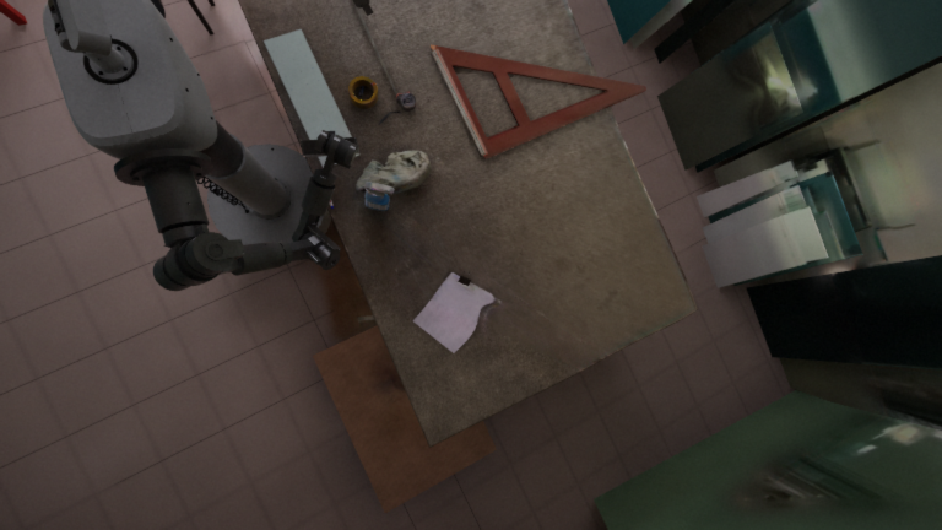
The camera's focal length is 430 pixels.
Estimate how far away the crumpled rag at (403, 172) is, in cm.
160.8
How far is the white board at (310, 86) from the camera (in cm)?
156.6
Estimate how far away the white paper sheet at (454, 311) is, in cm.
159.4
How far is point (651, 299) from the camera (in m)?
1.77
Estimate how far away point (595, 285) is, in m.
1.73
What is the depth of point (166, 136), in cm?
84.3
